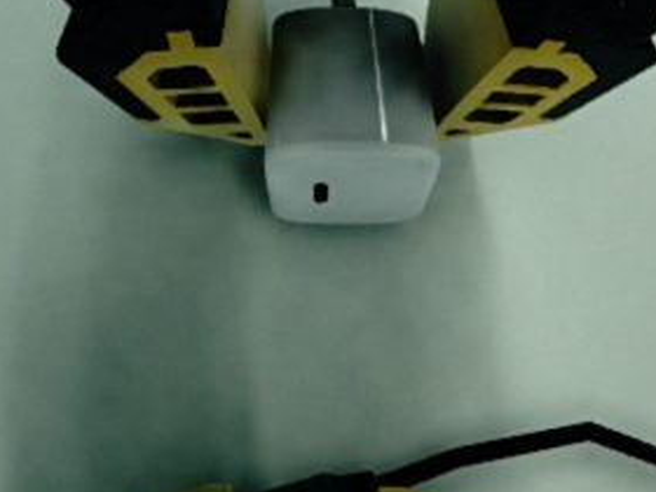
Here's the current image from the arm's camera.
nearest pick (the white charger adapter near x=354, y=62, the spot at pixel x=540, y=155): white charger adapter near x=354, y=62
the spot at pixel x=359, y=176 depth (cm): 10.8
depth difference (the spot at pixel x=617, y=247 farther than the spot at pixel x=310, y=453) (cm): 2.2
depth reading for the spot at pixel x=413, y=298 (cm): 12.2
